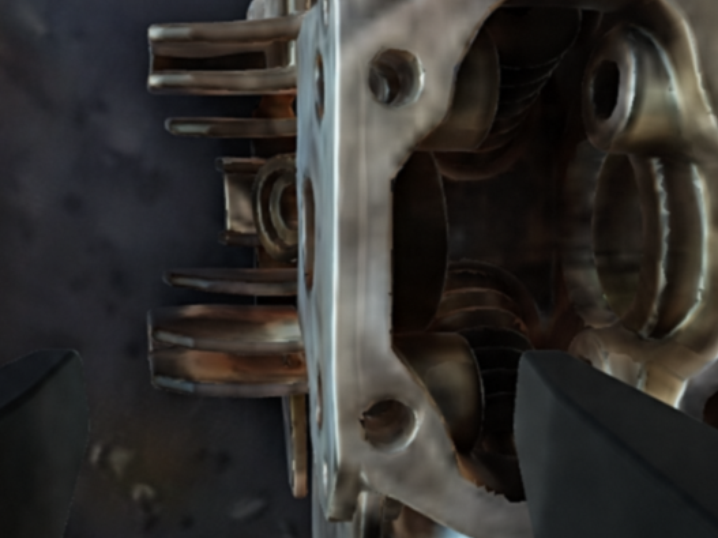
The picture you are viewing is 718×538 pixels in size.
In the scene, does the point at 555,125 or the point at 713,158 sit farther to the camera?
the point at 555,125

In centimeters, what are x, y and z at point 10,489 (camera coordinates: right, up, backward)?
(-2.9, -1.8, -7.1)

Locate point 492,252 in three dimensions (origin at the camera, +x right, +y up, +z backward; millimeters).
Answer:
(26, 3, -167)

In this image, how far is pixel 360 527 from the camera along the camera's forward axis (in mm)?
119

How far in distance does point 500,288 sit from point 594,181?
27mm

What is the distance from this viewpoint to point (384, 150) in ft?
0.361

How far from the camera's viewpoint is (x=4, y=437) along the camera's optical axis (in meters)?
0.069

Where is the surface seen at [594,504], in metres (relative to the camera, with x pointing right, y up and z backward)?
(0.019, -0.019, -0.068)

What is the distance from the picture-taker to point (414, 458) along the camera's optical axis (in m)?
0.117

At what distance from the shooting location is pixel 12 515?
0.071 meters

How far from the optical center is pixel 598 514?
6.7 cm

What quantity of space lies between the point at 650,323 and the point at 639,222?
0.045 metres

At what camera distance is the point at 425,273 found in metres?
0.128

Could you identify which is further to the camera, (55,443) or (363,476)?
(363,476)

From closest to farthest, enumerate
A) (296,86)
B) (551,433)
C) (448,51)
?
1. (551,433)
2. (448,51)
3. (296,86)

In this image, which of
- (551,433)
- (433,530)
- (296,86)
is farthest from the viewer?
(296,86)

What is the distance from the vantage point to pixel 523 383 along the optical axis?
0.287 feet

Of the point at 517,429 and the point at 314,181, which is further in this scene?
the point at 314,181

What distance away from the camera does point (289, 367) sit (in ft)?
0.577

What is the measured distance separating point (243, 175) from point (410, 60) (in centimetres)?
8.4

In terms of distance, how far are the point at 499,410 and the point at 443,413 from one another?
0.024 metres
